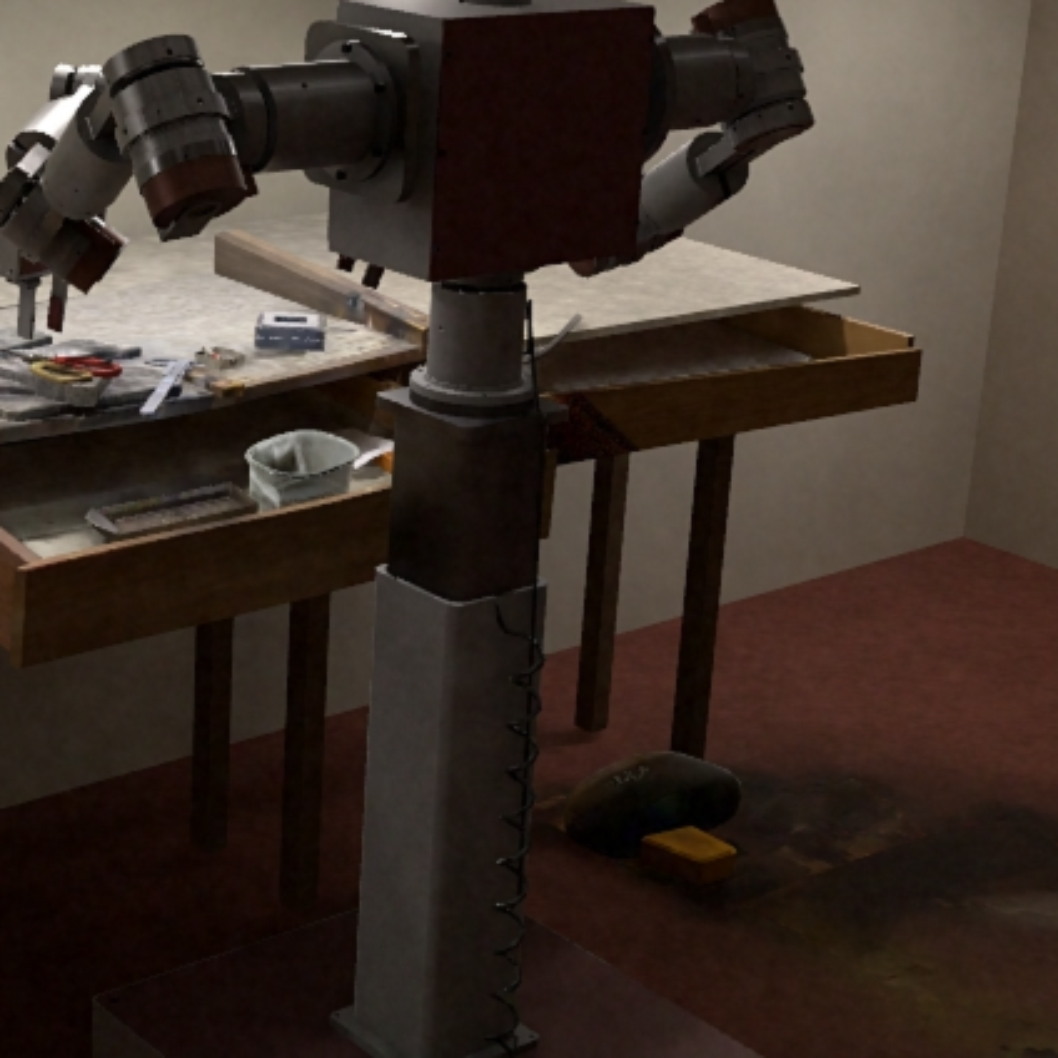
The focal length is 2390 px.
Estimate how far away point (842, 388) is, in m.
3.520
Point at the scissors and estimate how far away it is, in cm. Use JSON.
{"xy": [38, 363], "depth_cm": 293.9}
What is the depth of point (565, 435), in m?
3.228
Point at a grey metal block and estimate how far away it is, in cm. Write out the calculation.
Position in the image: (290, 338)
Edges: (255, 331), (326, 331)
Apparent span = 326 - 255 = 71 px
Actual span ≈ 9.5 cm
Distance = focal length * actual span / apparent span = 2390 * 9.5 / 71 = 319.8 cm
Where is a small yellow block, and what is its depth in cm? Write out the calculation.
Position in the image: (702, 857)
Edges: (643, 836), (733, 870)
Apparent span = sqrt((733 - 643)^2 + (870 - 836)^2) = 96 px
Actual span ≈ 15.2 cm
Distance = focal length * actual span / apparent span = 2390 * 15.2 / 96 = 378.4 cm
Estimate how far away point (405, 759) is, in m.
2.618
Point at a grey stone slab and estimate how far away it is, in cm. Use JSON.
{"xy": [123, 385], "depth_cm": 297.8}
